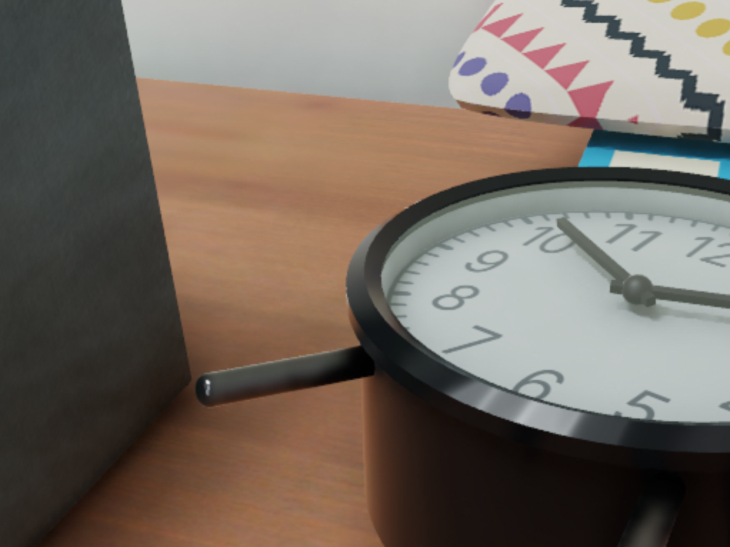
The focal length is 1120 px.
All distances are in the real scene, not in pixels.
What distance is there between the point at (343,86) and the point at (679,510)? In the real scene, the point at (343,86) and the point at (679,510) are separated by 30.3 centimetres, point to point.
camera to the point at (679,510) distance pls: The point at (679,510) is at a depth of 14.9 centimetres.
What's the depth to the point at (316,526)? Relative to the camera, the point at (316,526) sits at a depth of 21.0 centimetres.
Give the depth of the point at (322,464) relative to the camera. Seen from the camera, the point at (322,464) lies at a depth of 22.5 centimetres.
